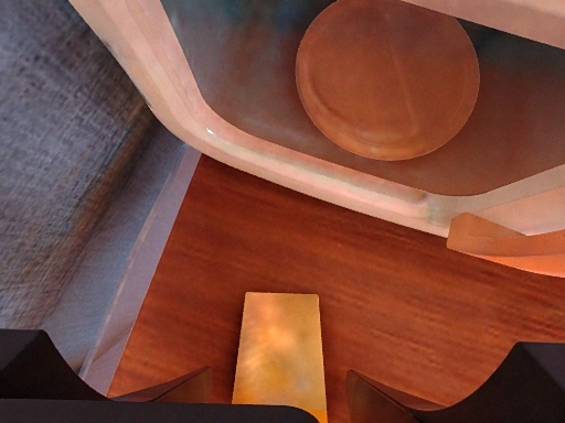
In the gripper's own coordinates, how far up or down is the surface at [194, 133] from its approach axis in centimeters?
Up: 10.1 cm
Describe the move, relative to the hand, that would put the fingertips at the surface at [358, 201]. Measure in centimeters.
Right: 3.6 cm, up: 7.0 cm, forward: 3.8 cm
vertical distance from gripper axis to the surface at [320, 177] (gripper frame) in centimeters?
Up: 8.2 cm
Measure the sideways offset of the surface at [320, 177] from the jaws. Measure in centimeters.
Right: 1.8 cm
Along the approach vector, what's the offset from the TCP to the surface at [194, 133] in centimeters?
About 4.1 cm
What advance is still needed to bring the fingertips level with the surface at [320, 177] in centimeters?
About 3.7 cm
